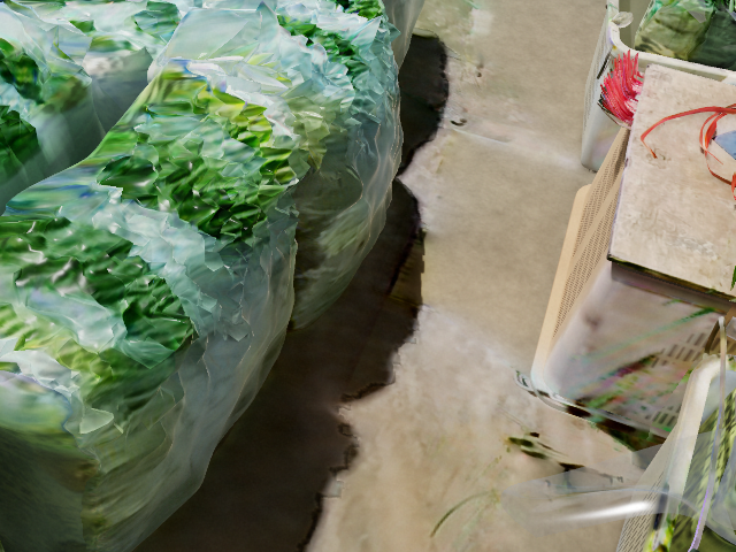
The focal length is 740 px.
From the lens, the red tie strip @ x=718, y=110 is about fifty-six inches away.
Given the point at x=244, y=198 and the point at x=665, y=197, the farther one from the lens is the point at x=665, y=197.
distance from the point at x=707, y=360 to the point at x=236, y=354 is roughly twenty-seven inches
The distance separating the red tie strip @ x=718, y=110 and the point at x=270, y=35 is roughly thirty-five inches.
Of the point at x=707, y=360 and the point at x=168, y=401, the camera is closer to the point at x=168, y=401.
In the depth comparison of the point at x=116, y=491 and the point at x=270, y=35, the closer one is the point at x=116, y=491.
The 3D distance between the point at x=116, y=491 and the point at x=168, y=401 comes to five inches.
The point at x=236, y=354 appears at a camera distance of thirty-nine inches.
